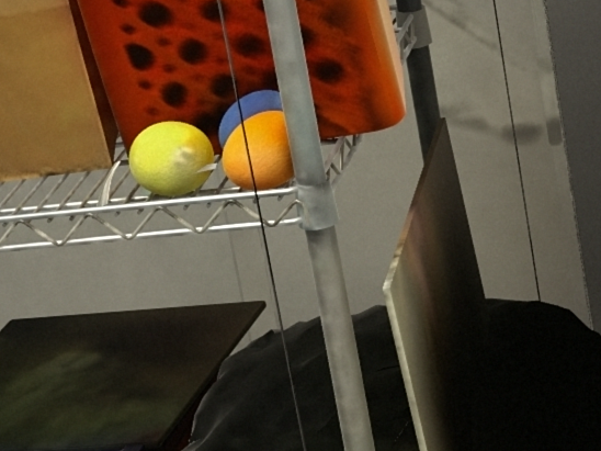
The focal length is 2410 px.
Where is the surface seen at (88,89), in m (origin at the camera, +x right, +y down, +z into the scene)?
(-0.184, -0.118, 2.085)

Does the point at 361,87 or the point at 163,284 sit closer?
the point at 361,87

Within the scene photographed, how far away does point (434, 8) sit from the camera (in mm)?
3058

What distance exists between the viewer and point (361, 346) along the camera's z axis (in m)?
2.411

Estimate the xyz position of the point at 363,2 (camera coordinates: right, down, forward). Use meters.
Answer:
(0.053, -0.187, 2.026)

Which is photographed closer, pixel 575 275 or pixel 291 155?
pixel 291 155

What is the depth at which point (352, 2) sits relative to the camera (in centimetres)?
202.0

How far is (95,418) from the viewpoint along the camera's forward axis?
94.86 inches

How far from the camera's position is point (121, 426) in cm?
238.2

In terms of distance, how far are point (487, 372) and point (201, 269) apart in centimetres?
98.2

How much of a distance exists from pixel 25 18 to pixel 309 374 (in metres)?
0.498

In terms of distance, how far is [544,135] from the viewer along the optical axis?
3094mm

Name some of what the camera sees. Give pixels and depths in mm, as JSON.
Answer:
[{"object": "yellow ball", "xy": [162, 156], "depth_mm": 1984}]

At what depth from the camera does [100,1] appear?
2021 mm

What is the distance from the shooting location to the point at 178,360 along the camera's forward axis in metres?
2.514

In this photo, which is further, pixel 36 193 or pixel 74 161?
pixel 36 193

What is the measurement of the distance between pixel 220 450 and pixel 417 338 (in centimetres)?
26.1

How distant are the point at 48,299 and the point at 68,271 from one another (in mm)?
53
